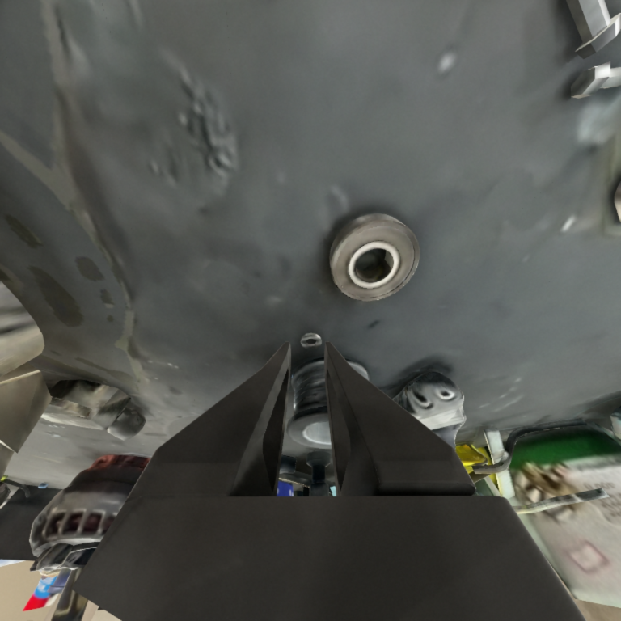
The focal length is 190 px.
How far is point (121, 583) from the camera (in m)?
0.027
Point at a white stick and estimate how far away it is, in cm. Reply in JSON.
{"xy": [496, 457], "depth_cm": 19.0}
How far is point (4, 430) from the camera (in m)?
0.078
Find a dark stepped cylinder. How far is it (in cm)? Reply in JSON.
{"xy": [323, 458], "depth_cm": 24.0}
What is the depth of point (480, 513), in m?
0.032
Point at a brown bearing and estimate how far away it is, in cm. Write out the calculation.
Location: (375, 235)
Endpoints: (347, 296), (397, 220)
Size in the image = √((397 - 347)² + (296 - 220)²) = 91 px
Real size ≈ 3.4 cm
Distance from the camera = focal length × real size / size in the image = 190 × 3.4 / 91 = 7.1 cm
